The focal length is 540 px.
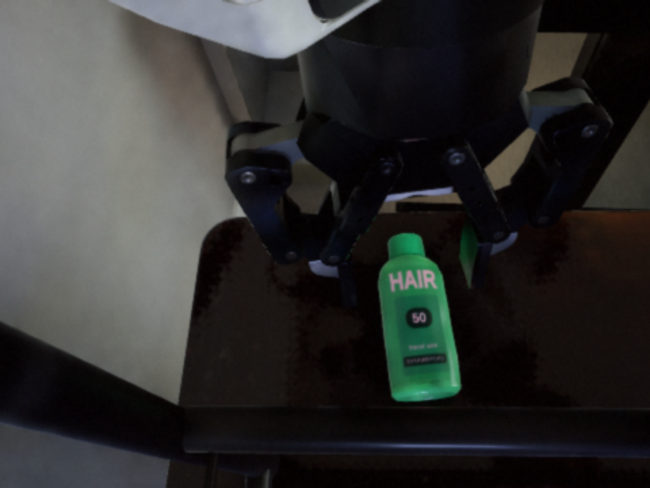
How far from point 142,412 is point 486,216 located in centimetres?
14.9

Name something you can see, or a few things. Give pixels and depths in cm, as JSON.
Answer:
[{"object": "green shampoo bottle", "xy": [406, 350], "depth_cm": 29.6}, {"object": "black metal rack", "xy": [98, 411], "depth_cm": 12.0}]

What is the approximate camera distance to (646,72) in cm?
67.2

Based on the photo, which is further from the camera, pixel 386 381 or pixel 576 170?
pixel 386 381

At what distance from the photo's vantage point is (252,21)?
0.078 meters

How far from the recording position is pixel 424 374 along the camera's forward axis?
0.947ft

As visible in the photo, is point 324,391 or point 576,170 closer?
point 576,170

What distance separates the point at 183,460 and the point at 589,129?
18.1 cm

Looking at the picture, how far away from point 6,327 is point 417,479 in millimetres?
250

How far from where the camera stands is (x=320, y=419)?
0.165 m

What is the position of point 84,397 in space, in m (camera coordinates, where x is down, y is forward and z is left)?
(0.032, 0.114, 0.050)

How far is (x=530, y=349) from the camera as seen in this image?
0.314 m

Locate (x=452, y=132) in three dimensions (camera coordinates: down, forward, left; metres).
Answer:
(-0.032, 0.154, -0.037)

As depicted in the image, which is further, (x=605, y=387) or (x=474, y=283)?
(x=605, y=387)

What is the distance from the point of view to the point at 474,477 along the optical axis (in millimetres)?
287

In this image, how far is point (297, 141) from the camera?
0.629 feet

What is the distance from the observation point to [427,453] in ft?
0.530

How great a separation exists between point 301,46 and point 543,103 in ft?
0.439
